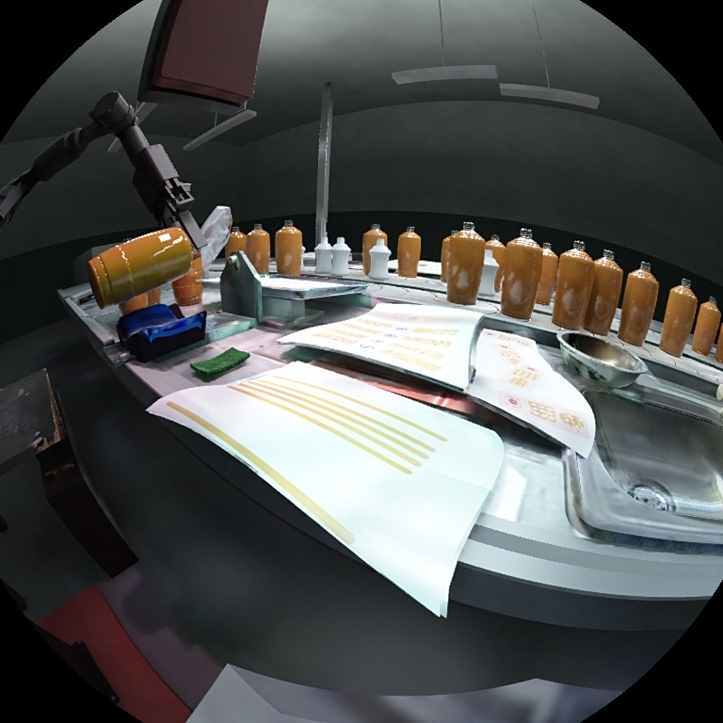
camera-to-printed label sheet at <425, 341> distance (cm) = 40.5
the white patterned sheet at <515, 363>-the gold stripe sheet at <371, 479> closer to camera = gold stripe sheet
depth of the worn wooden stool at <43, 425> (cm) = 38.3
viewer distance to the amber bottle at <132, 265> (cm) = 29.1
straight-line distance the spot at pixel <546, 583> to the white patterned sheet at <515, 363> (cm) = 30.1
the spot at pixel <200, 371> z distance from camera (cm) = 29.3
